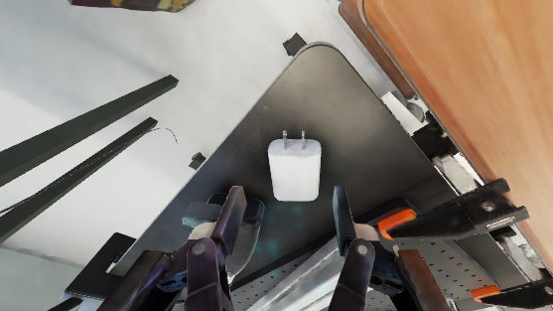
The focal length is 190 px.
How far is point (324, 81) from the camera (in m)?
0.126
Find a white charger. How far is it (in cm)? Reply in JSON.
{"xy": [288, 175], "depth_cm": 14.3}
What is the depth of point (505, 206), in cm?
13.9
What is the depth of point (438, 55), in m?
0.099
